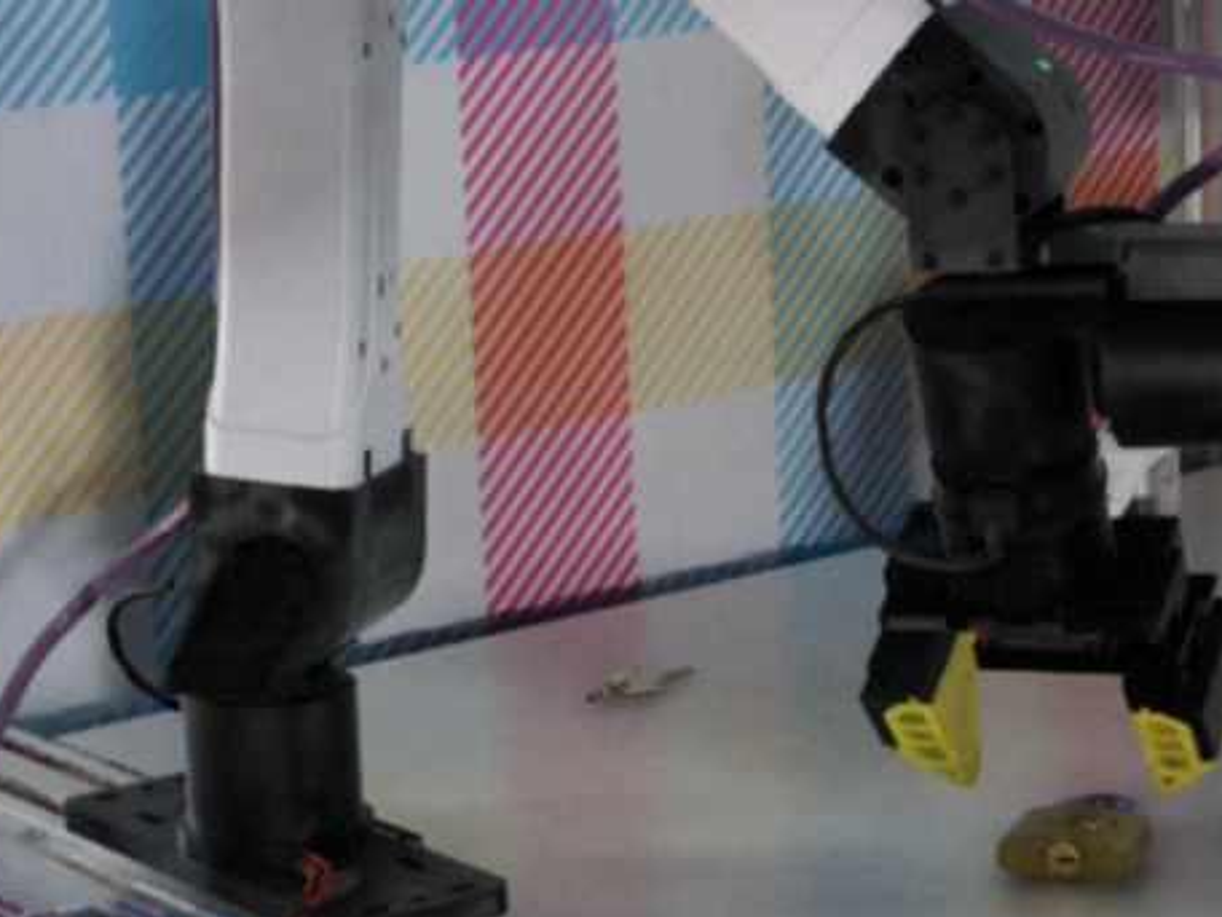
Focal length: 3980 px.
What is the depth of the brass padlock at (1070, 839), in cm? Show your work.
Actual size: about 5.5 cm
Opposite edges: (1002, 839), (1152, 839)
Size in the image = 1152 - 1002 = 150 px
Depth = focal length * actual size / size in the image = 3980 * 5.5 / 150 = 145.9 cm
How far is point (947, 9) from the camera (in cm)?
126.5
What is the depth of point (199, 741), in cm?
139.5
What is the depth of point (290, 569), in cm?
135.9
